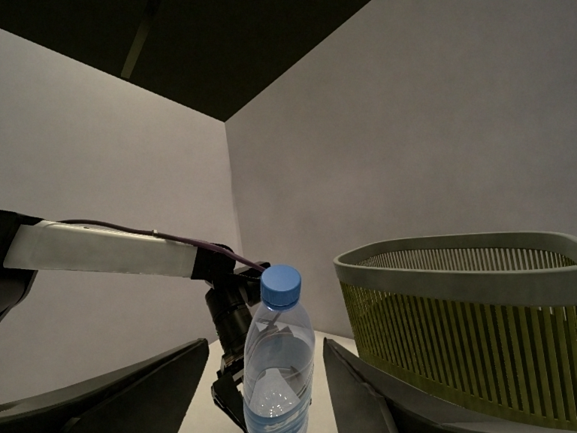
**Question:** Tell me how far into the scene the clear plastic bottle at (291, 379) sits, measured from the camera.
**Answer:** roughly 0.151 metres

**Question:** Is the surface at (506, 242) or is the surface at (545, 292) the farther one from the camera?
**Answer:** the surface at (506, 242)

**Question:** Which sits further from the lens, the surface at (92, 244) or the green bin at (478, 340)?
**Answer:** the green bin at (478, 340)

**Question:** What's the distance from my viewpoint to the surface at (269, 271)?
**Answer:** roughly 0.155 metres

**Question:** Work out how far the surface at (506, 242) is from the surface at (244, 289).
**Answer:** roughly 0.431 metres

**Question:** Estimate depth: the surface at (361, 346).
**Answer:** roughly 0.248 metres

**Question:** If I'm looking through this camera, how far away is the surface at (46, 262)?
**Answer:** roughly 0.213 metres

**Question:** Along the viewing direction, how far away is the surface at (244, 289)?
**Answer:** roughly 0.345 metres

